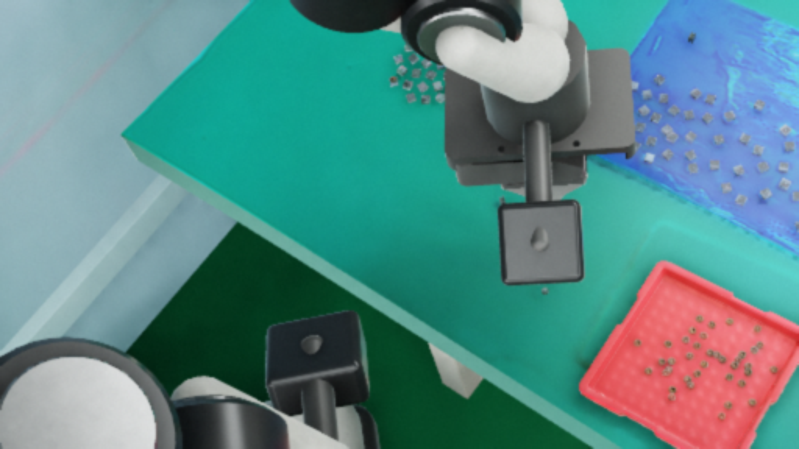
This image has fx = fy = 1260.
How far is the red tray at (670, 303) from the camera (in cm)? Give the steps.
Actual span ≈ 9.6 cm
Edges: (622, 322), (770, 405)
Span in pixels = √((770 - 622)² + (405 - 322)²) = 170 px
Depth = focal length · actual span / span in pixels = 1260 · 9.6 / 170 = 71.2 cm
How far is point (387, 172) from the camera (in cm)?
84.4
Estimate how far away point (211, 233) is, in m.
1.700
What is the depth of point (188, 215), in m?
1.635
